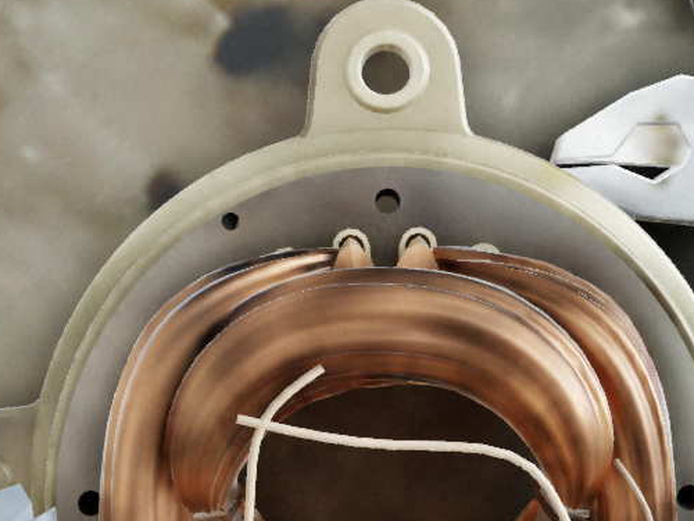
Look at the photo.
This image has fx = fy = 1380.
Input: Depth reading at pixel [60, 491]? Use inches. A rough figure will do.
Output: About 7in from the camera.
Input: Depth estimate for pixel [572, 184], please. Use inches. A rough figure will do.
Output: Around 8in.
Input: Looking at this photo, is pixel [125, 341] or pixel [283, 510] farther from where the picture was taken?
Output: Pixel [283, 510].
Input: Can you tell how far pixel [418, 328] is from the camera? Use inches. A rough figure will do.
Output: Somewhere near 6in.
Input: Does pixel [124, 195] sit beyond the 20in mark from the camera?
Output: no
Input: How far into the scene is pixel [635, 136], counting from the camera? Use inches. A rough figure will do.
Output: Pixel [635, 136] sits about 9in away.
